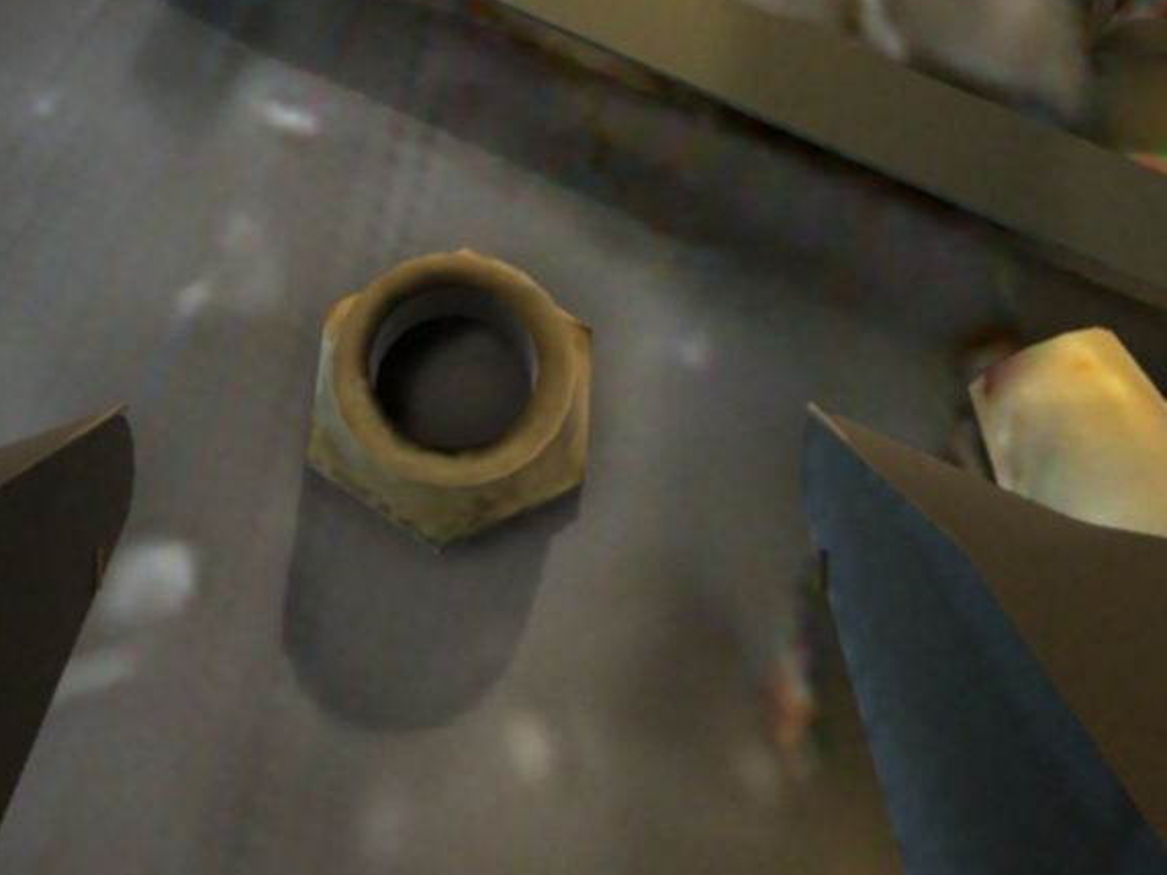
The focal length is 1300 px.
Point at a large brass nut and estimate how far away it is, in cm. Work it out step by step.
Pixel: (456, 487)
Edges: (434, 551), (473, 251)
Apparent size = sqrt((473 - 434)^2 + (551 - 251)^2) = 303 px
Actual size: about 2.7 cm
Distance from the camera = focal length * actual size / apparent size = 1300 * 2.7 / 303 = 11.6 cm
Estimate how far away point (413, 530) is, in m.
0.114
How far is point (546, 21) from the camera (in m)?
0.127
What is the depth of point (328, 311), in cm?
12.1
